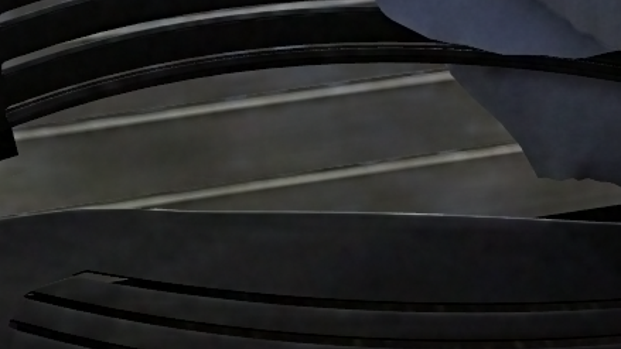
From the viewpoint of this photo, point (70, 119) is 1.41 meters away.
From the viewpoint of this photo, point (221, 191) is 1.48 meters away.
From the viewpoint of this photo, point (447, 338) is 1.07 meters away.
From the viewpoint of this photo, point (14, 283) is 1.05 meters away.
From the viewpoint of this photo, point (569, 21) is 0.94 meters away.
